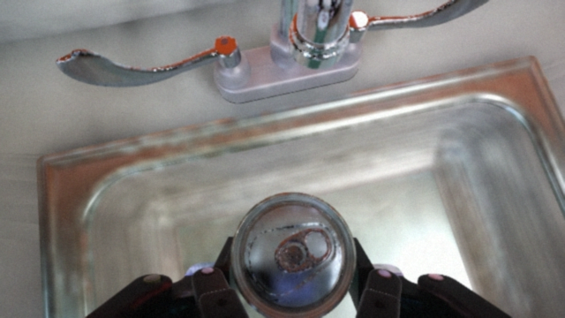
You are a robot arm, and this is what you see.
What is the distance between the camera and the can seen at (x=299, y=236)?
Approximately 13.2 cm.
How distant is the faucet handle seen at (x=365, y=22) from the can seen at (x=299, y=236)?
I get 17.8 cm.
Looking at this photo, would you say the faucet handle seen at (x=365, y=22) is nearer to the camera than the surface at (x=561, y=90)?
Yes
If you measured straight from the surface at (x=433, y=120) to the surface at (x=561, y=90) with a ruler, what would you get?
Around 11.5 cm, point to point.
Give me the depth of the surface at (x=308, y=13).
I'd estimate 8.8 cm.
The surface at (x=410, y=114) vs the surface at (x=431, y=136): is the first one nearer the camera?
Yes
